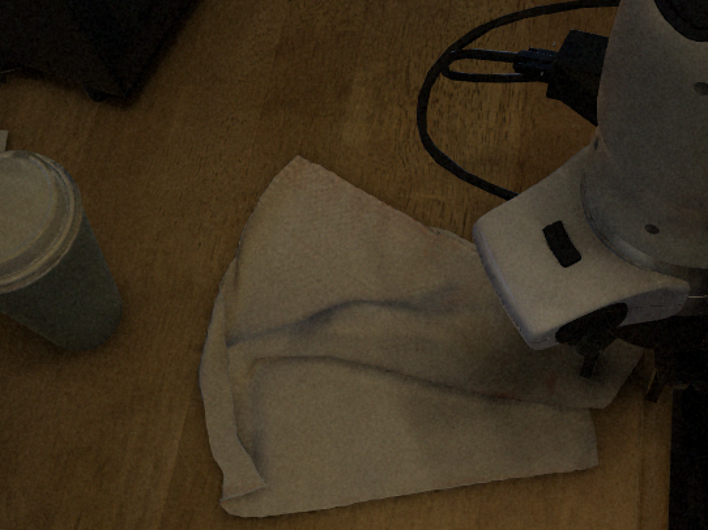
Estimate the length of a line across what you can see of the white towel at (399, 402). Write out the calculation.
Actual size ≈ 23.8 cm
Endpoints: (213, 308), (541, 475)
Size in the image = √((541 - 213)² + (475 - 308)²) = 368 px
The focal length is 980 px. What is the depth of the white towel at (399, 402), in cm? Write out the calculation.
Depth = focal length × actual size / size in the image = 980 × 23.8 / 368 = 63.4 cm
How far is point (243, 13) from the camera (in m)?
0.782
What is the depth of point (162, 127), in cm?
74.4
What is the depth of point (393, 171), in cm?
69.8
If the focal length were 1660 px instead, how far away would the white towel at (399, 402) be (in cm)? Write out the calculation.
Depth = focal length × actual size / size in the image = 1660 × 23.8 / 368 = 107.4 cm
